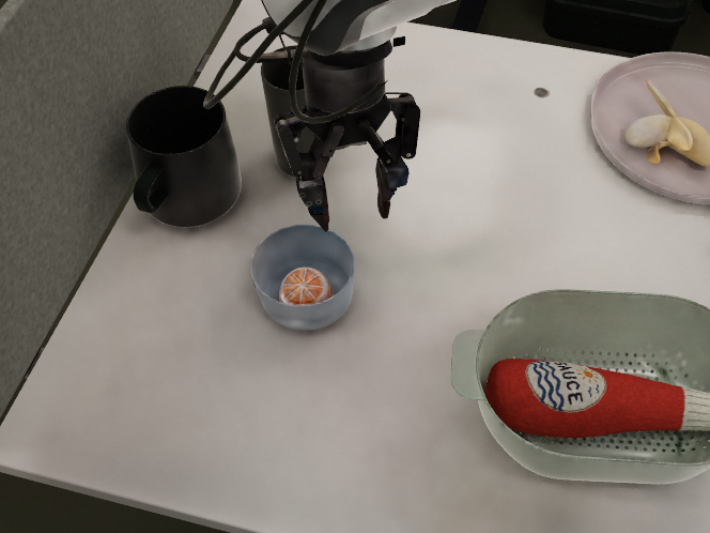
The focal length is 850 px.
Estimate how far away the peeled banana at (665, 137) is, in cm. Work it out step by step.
True size ≈ 6.7 cm
Edge pixels: (646, 159), (683, 117)
Size in pixels = √((683 − 646)² + (159 − 117)²) = 56 px
Distance from the camera = focal length × true size ÷ size in pixels = 850 × 6.7 ÷ 56 = 101.7 cm
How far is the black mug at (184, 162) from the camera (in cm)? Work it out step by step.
True size ≈ 16.4 cm
Edge pixels: (177, 85), (191, 226)
Size in pixels = √((191 − 177)² + (226 − 85)²) = 142 px
Distance from the camera = focal length × true size ÷ size in pixels = 850 × 16.4 ÷ 142 = 98.2 cm
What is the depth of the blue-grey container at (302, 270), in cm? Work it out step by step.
True size ≈ 11.7 cm
Edge pixels: (302, 224), (302, 329)
Size in pixels = 329 − 224 = 105 px
Distance from the camera = focal length × true size ÷ size in pixels = 850 × 11.7 ÷ 105 = 94.7 cm
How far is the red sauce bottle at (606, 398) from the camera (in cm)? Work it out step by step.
True size ≈ 6.2 cm
Edge pixels: (603, 435), (609, 370)
Size in pixels = √((609 − 603)² + (435 − 370)²) = 65 px
Distance from the camera = focal length × true size ÷ size in pixels = 850 × 6.2 ÷ 65 = 81.1 cm
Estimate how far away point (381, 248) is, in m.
0.994
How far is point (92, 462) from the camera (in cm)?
83.2
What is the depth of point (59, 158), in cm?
87.6
